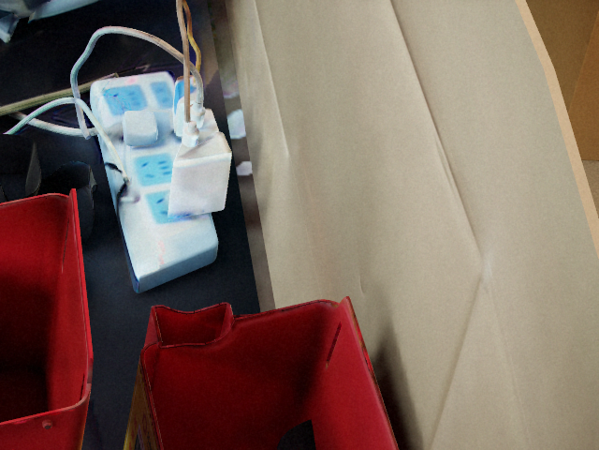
The distance separating the tall white usb charger at <194, 187> and the surface at <513, 183> is roughly 60.9 centimeters.
The estimated depth of the surface at <170, 109> from the camera is 156.9 centimeters.
Judging by eye, the surface at <583, 238> is 76.9 centimeters from the camera.
Judging by eye, the white plug at <139, 127> is 152.5 centimeters from the camera.
The camera depth at the white cables at <58, 101> is 152.6 centimeters.
As the crow flies, the white plug at <139, 127> to the white cables at <58, 101> is 6.8 centimeters.
The actual distance between the surface at <170, 109> and the surface at <583, 238> is close to 83.5 centimeters.
Judging by eye, the tall white usb charger at <194, 187> is 146.0 centimeters from the camera.
